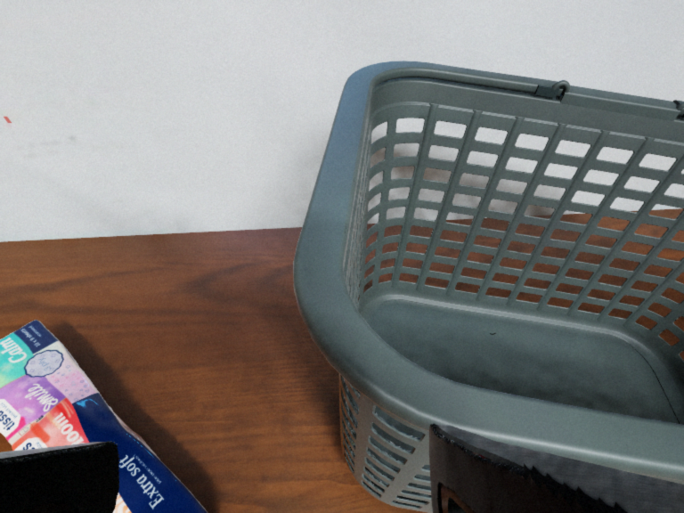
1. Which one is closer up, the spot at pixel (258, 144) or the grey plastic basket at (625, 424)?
The grey plastic basket at (625, 424)
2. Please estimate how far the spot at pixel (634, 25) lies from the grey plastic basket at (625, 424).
21.3 inches
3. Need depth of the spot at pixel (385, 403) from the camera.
4.7 inches
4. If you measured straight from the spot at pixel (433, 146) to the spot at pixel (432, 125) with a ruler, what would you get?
7.8 inches
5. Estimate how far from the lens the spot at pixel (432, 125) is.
13.5 inches
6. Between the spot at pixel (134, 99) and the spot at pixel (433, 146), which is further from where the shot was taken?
The spot at pixel (433, 146)
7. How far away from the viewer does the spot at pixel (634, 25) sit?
18.3 inches
